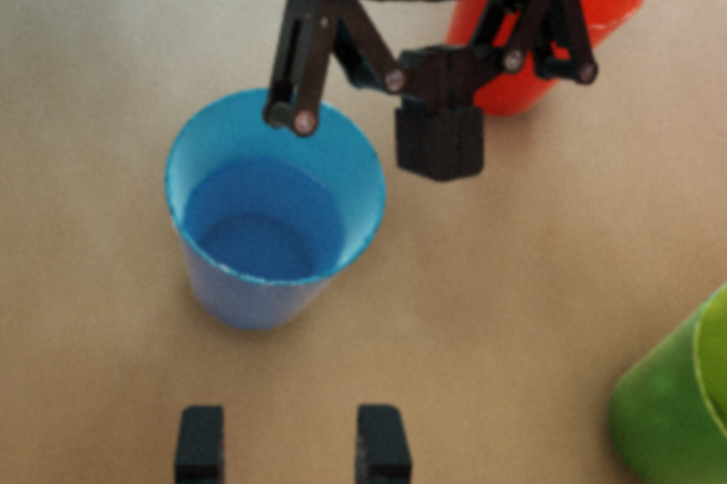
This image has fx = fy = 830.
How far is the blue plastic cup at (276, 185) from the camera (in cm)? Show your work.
Actual size ≈ 7.8 cm
Edges: (188, 268), (349, 118)
Size in pixels = √((349 - 188)² + (268 - 118)²) = 220 px
Depth = focal length · actual size / size in pixels = 830 · 7.8 / 220 = 29.4 cm
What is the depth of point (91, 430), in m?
0.317
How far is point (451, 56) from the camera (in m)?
0.211
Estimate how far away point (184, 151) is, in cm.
29.1
